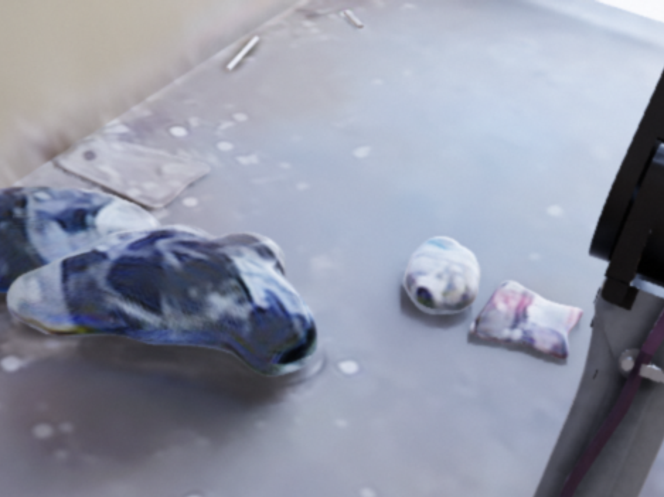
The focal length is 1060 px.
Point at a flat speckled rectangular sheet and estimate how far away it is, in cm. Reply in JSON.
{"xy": [130, 170], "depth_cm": 111.9}
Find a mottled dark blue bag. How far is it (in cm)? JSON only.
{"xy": [218, 285], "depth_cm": 88.0}
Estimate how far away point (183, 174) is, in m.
1.12
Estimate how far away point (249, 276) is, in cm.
89.0
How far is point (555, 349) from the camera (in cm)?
98.2
